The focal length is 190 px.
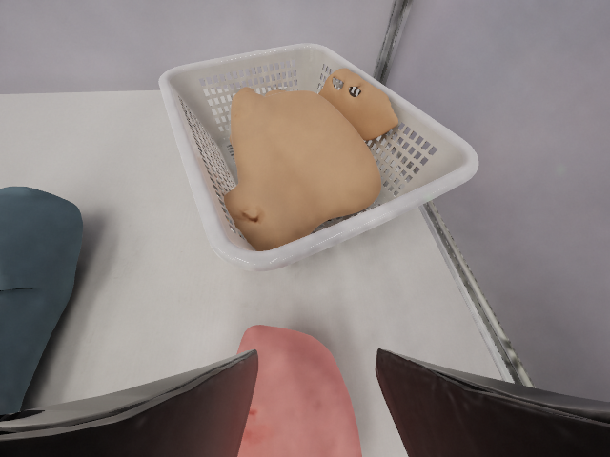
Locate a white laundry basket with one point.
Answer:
[460,161]

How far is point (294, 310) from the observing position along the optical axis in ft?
0.69

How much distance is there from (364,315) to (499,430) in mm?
188

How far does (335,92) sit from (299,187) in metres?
0.18

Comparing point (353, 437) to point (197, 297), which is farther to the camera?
point (197, 297)

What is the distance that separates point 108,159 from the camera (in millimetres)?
330

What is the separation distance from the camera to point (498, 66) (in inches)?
9.34

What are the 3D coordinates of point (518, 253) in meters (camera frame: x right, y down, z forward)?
(0.258, 0.031, 0.231)

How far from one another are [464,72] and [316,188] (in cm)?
29.5

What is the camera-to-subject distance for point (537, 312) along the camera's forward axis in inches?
8.55

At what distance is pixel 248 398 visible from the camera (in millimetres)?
74

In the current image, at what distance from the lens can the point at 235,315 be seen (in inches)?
8.19

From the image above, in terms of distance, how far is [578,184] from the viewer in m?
0.18

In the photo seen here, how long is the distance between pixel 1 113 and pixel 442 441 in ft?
2.63

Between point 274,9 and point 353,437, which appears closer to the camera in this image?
point 353,437

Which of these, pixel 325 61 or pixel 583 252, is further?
pixel 325 61

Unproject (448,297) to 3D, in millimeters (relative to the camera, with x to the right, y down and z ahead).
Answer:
(166, 80, 221)

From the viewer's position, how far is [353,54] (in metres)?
0.46
